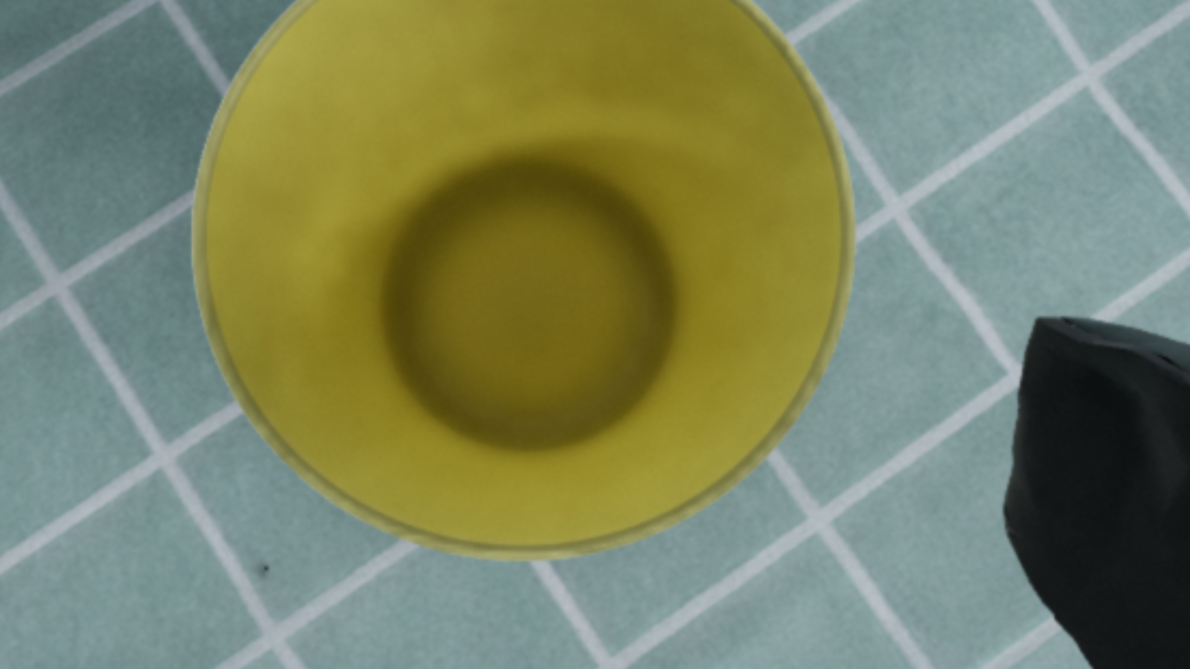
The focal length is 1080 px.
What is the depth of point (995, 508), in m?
0.201
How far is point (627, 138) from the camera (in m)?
0.181
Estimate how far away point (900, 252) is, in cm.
20.8
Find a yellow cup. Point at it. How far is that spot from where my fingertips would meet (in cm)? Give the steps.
Where the fingertips would meet: at (506, 401), depth ≈ 10.5 cm
Yellow cup: at (579, 349), depth ≈ 20.2 cm
Ahead = object depth − fingertip depth = 20.2 − 10.5 = 9.7 cm
Right of the fingertips ≈ 1.1 cm
Down from the fingertips ≈ 0.1 cm
Distance = √(ahead² + right² + down²) = √(9.7² + 1.1² + 0.1²) = 9.8 cm
